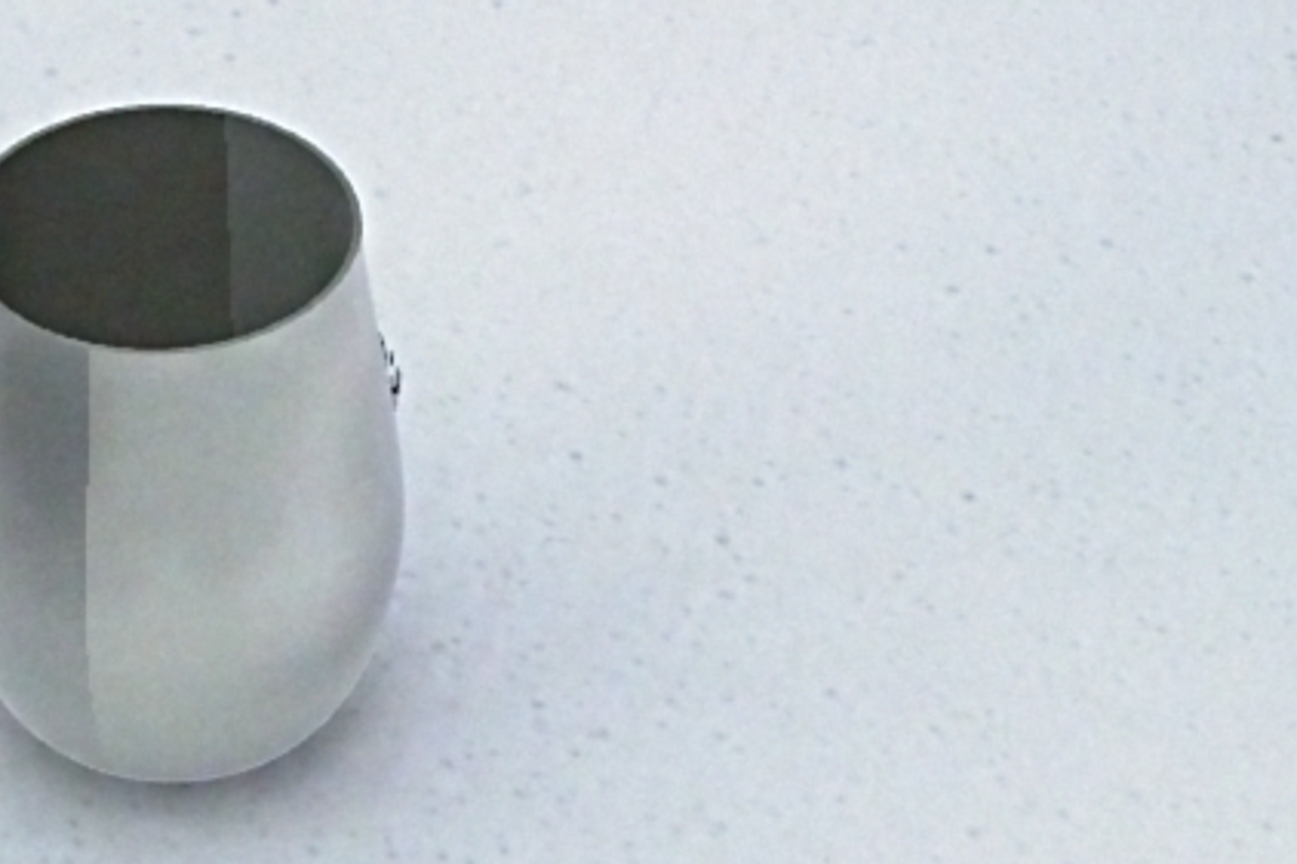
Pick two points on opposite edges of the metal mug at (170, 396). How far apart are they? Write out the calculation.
Actual span ≈ 12.5 cm
Edges: (170, 104), (170, 780)
Span in pixels = 780 − 104 = 676 px
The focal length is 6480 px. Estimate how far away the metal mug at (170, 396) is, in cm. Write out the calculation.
Depth = focal length × actual span ÷ span in pixels = 6480 × 12.5 ÷ 676 = 119.8 cm
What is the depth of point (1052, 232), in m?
1.343
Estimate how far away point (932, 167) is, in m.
1.359
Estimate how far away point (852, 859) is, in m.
1.204
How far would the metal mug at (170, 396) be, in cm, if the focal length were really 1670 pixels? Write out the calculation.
Depth = focal length × actual span ÷ span in pixels = 1670 × 12.5 ÷ 676 = 30.9 cm
